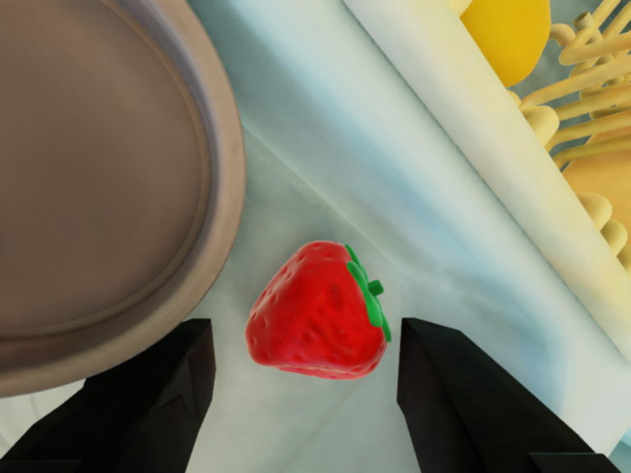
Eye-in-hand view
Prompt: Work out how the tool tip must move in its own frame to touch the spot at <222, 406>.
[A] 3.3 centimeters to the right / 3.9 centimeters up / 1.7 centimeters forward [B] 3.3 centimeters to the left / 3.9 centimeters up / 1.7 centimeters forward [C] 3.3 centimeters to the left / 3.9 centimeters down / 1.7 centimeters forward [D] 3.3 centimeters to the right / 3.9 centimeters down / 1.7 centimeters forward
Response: [C] 3.3 centimeters to the left / 3.9 centimeters down / 1.7 centimeters forward

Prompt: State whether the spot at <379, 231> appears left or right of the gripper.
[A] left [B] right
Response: [B] right

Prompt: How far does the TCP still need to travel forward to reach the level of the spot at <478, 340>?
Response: 0.9 centimeters

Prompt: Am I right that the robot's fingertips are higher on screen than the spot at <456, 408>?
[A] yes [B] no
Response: [A] yes

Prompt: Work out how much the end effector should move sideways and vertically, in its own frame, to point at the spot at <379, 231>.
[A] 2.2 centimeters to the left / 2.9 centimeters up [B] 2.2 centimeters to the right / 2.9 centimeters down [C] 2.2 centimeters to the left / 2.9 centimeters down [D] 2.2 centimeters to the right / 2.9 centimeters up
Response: [D] 2.2 centimeters to the right / 2.9 centimeters up

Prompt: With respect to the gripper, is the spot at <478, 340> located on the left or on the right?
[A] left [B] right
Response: [B] right

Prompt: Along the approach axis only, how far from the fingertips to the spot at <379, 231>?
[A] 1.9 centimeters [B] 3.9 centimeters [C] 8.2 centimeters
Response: [A] 1.9 centimeters

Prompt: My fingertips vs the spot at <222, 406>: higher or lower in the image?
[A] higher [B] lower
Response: [A] higher

